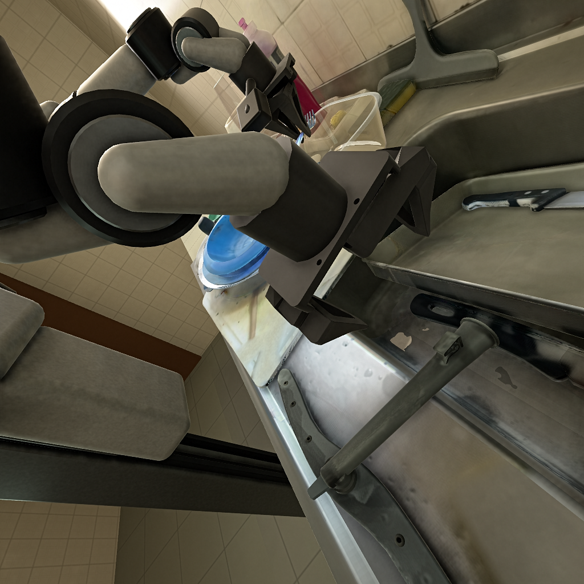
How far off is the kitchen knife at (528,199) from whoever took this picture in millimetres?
362
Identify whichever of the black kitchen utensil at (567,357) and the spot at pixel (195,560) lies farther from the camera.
spot at pixel (195,560)
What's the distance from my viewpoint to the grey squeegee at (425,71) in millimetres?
444
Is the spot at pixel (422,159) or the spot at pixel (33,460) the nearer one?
spot at pixel (422,159)
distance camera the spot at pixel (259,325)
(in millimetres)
435
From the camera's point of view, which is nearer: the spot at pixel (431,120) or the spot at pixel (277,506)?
spot at pixel (431,120)
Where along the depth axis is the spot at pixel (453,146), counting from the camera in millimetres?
423
